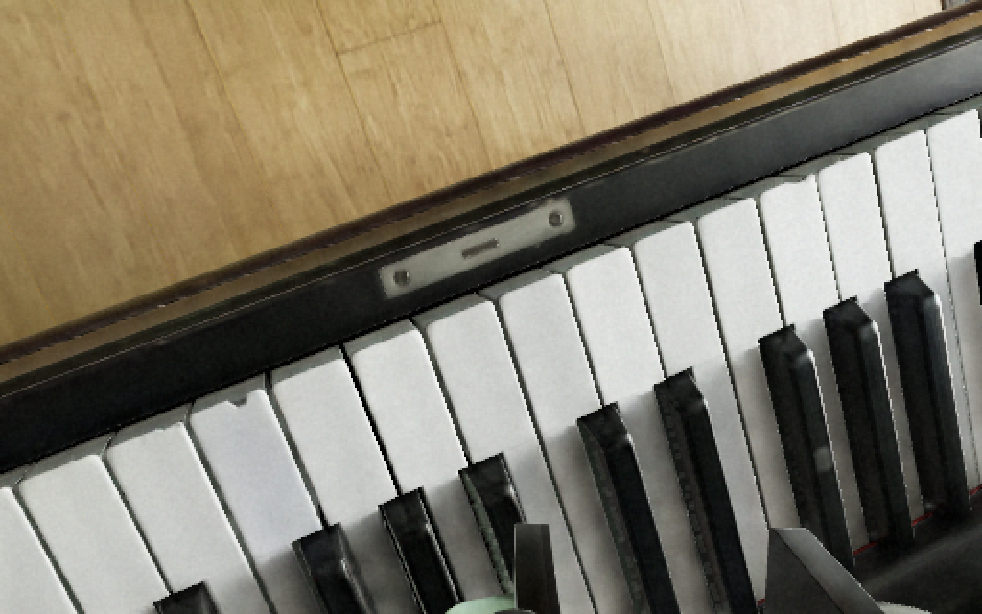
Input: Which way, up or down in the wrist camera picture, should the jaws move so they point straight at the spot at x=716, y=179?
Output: up
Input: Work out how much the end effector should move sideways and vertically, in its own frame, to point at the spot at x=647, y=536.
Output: right by 0.017 meters, then down by 0.032 meters
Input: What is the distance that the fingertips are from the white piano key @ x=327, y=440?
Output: 0.109 meters
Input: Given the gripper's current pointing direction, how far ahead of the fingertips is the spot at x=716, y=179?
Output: 0.125 meters
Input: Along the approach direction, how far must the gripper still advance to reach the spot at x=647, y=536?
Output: 0.091 meters
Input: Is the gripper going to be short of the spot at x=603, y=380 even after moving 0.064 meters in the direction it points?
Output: yes
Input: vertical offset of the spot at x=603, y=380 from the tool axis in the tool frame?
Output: up by 0.019 meters
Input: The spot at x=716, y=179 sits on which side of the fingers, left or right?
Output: right
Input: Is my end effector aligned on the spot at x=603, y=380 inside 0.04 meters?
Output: yes
